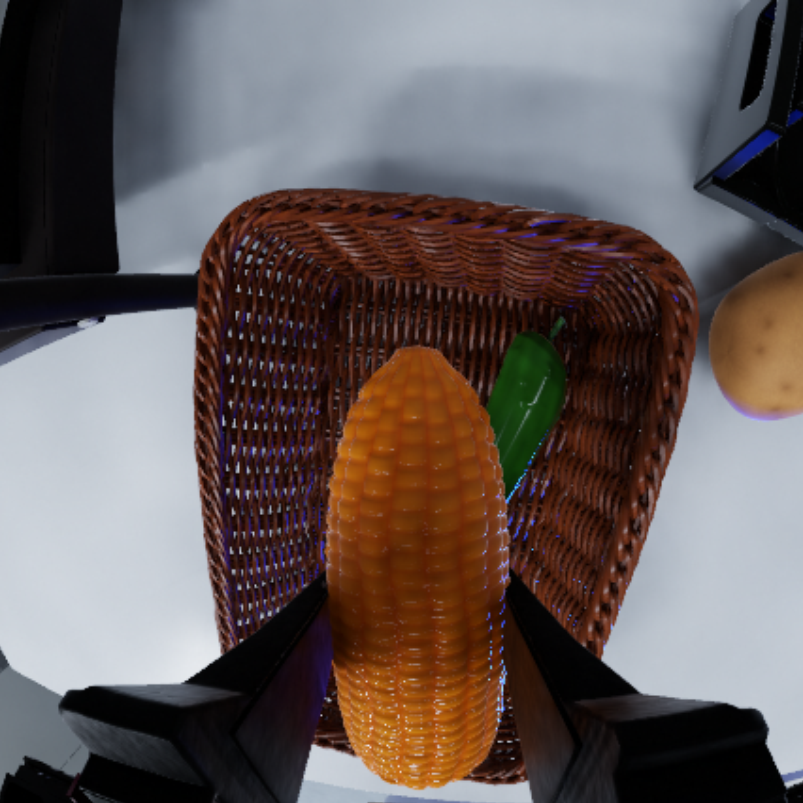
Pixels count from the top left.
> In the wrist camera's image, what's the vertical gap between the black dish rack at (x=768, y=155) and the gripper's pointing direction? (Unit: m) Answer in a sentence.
Nudge it 0.146m up.
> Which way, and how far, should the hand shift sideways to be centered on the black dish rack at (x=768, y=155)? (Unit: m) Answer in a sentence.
It comes to 0.148m right.
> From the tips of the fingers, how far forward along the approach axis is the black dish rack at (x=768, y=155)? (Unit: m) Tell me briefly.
Something like 0.081m.
